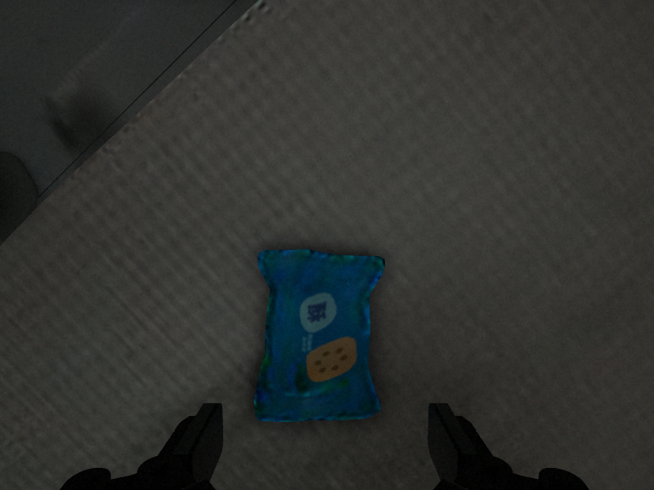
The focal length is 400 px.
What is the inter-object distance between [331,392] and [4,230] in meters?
1.032

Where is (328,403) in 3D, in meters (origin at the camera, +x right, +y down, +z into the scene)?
(0.001, 0.094, 0.237)

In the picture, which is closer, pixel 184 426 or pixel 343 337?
pixel 184 426

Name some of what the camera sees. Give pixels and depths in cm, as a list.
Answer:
- blue wrapped snack packet [331, 373]: 23.1 cm

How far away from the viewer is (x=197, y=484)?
107 mm

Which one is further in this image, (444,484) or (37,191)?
(37,191)

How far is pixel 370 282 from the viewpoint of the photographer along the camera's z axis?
23.4 cm

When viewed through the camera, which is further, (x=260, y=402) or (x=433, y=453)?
(x=260, y=402)

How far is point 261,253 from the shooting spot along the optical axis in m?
0.232

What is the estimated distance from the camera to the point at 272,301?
236mm

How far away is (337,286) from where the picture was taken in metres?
0.229

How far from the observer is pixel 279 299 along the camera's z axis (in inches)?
9.21

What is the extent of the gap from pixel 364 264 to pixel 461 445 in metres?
0.114

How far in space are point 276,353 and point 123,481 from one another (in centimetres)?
11.7

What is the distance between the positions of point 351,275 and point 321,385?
0.065 metres

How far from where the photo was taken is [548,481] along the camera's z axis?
11.6cm

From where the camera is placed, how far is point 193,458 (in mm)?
131

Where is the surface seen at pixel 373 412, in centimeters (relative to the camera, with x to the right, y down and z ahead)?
(2.8, 10.0, 24.2)
